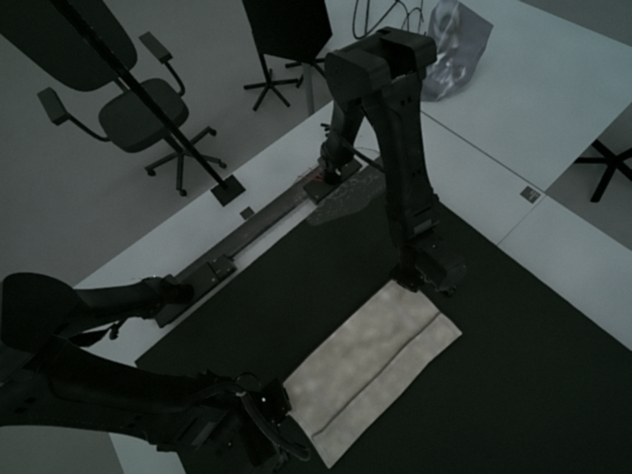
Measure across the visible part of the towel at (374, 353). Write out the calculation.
Physical span ≈ 45.3 cm
Edge pixels: (300, 430), (430, 297)
Apparent span = √((430 - 300)² + (430 - 297)²) = 186 px
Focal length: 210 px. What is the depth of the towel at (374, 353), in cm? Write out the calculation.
Distance = focal length · physical span / apparent span = 210 · 45.3 / 186 = 51.1 cm
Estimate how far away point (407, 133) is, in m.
0.281
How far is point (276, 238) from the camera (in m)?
0.687
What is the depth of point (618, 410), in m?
0.477
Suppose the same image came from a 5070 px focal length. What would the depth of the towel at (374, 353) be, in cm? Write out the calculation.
Distance = focal length · physical span / apparent span = 5070 · 45.3 / 186 = 1234.8 cm
